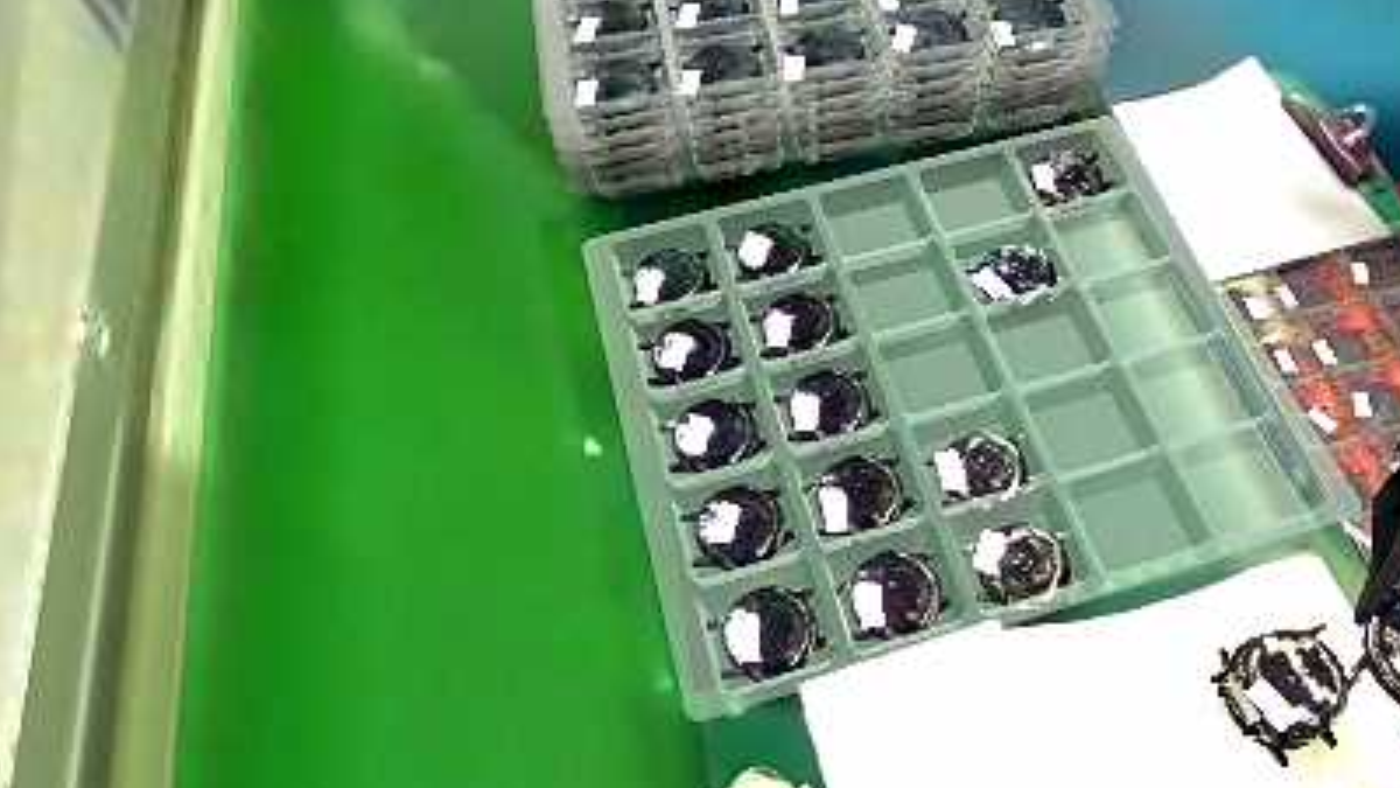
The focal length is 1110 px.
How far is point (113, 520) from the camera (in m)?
0.546
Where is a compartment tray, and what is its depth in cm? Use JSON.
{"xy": [1170, 365], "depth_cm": 60.9}
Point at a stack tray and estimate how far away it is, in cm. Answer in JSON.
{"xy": [943, 117], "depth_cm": 68.5}
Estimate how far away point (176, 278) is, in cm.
66.3
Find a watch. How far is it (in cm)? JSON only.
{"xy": [908, 590], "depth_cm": 52.9}
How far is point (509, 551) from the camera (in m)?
0.562
